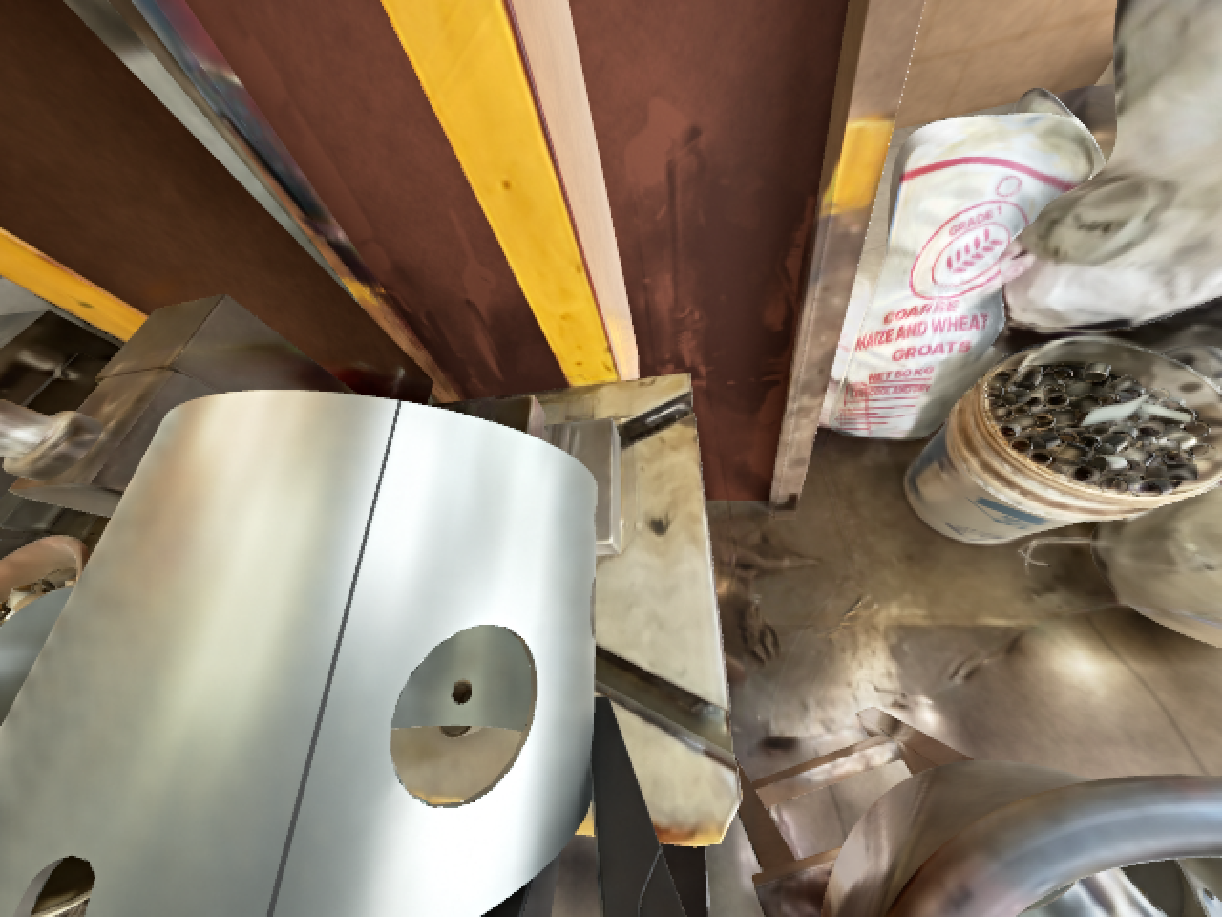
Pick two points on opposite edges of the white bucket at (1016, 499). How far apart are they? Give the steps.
Actual span ~ 31.2 cm
Opposite edges: (1045, 342), (1078, 523)
Span in pixels = sqrt((1078 - 1045)**2 + (523 - 342)**2) = 184 px
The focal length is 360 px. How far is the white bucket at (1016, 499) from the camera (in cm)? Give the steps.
Depth = focal length * actual span / span in pixels = 360 * 31.2 / 184 = 61.0 cm
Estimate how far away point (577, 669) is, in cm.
7.5
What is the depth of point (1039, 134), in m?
0.54
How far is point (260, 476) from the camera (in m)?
0.06
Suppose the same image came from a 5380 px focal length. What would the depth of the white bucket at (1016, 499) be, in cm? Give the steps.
Depth = focal length * actual span / span in pixels = 5380 * 31.2 / 184 = 912.3 cm
